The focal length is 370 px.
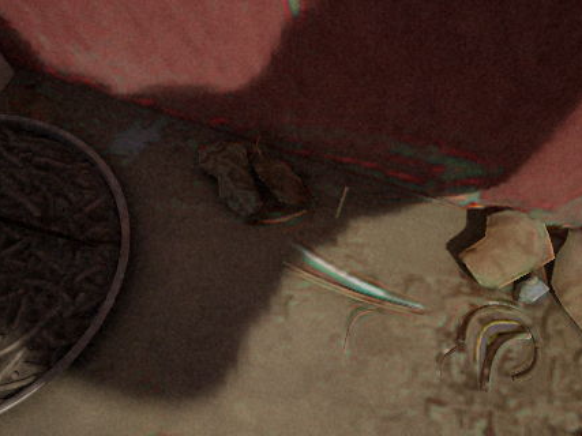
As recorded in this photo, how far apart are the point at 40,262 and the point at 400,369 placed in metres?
0.190

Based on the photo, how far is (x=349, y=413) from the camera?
0.185 metres

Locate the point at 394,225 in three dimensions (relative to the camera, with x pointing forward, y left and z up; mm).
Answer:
(228, -63, -5)

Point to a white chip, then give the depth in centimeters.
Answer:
(524, 296), 21.5 centimeters

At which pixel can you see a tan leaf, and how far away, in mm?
[504,251], 215 mm

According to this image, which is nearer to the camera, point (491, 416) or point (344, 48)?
point (344, 48)

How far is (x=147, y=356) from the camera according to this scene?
0.182 meters

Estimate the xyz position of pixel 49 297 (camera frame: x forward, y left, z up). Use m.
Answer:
(0.176, 0.116, -0.038)

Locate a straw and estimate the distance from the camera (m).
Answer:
(394, 307), 0.206 m

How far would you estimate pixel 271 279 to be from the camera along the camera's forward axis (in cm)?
20.5

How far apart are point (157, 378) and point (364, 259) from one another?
12.6 cm

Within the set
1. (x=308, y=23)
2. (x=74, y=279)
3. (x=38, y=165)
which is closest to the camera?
(x=308, y=23)

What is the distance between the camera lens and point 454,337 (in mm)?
207

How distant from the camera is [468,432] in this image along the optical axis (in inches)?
7.46

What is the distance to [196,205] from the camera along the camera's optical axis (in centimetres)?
21.6

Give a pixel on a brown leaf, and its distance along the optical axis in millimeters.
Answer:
(286, 181), 215 millimeters

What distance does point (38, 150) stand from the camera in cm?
20.4

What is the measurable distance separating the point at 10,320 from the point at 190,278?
0.083 metres

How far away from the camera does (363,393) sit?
0.189 metres

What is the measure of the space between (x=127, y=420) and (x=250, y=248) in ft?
0.330

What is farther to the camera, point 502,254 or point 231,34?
point 502,254
